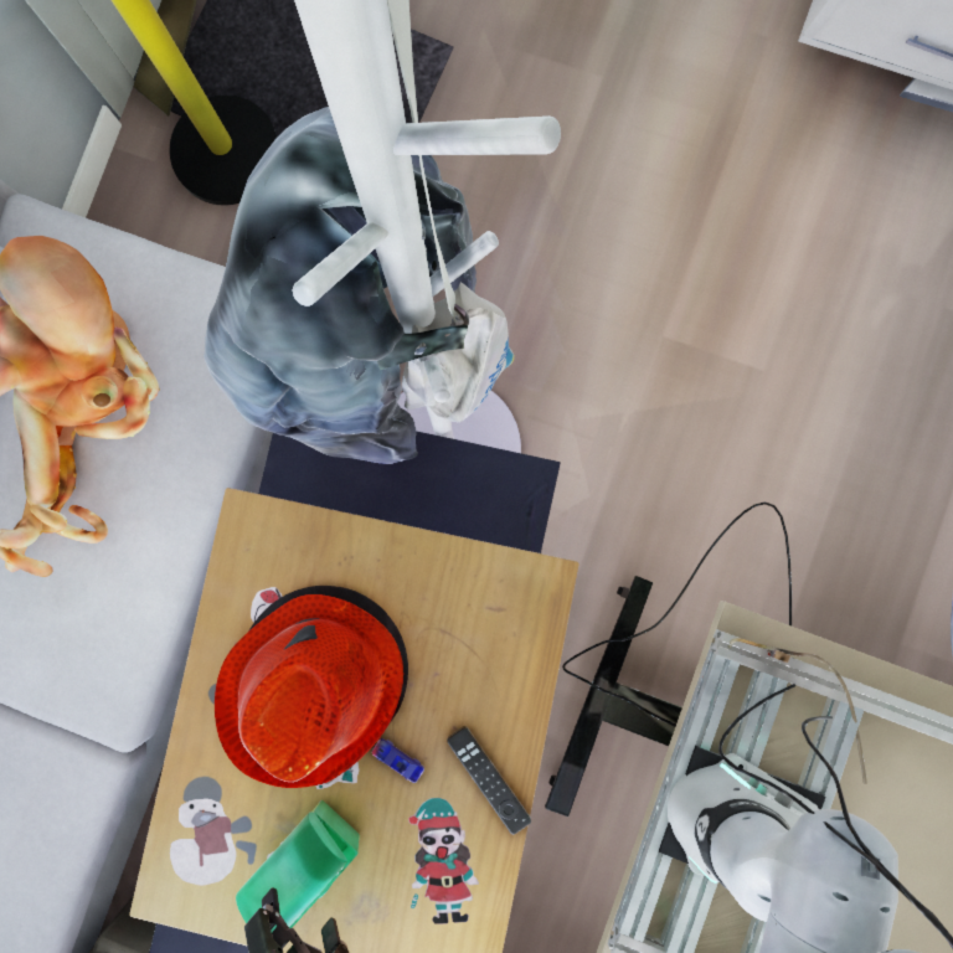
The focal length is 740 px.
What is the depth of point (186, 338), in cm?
158.2
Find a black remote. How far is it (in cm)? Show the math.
Position in the image: (467, 751)
Endpoints: (455, 732), (523, 828)
Apparent span = sqrt((523 - 455)^2 + (828 - 732)^2) = 118 px
Actual span: about 15.1 cm
Distance = focal length * actual span / apparent span = 740 * 15.1 / 118 = 94.7 cm
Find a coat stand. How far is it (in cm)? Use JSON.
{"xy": [361, 68], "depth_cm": 34.8}
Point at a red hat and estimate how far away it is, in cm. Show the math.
Position in the image: (315, 740)
Endpoints: (234, 764), (378, 621)
Apparent span = sqrt((378 - 234)^2 + (764 - 621)^2) = 203 px
Actual span: about 26.1 cm
Distance = focal length * actual span / apparent span = 740 * 26.1 / 203 = 95.1 cm
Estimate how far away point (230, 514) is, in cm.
103.3
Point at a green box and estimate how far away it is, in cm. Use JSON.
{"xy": [298, 869], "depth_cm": 89.4}
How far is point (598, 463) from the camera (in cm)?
194.7
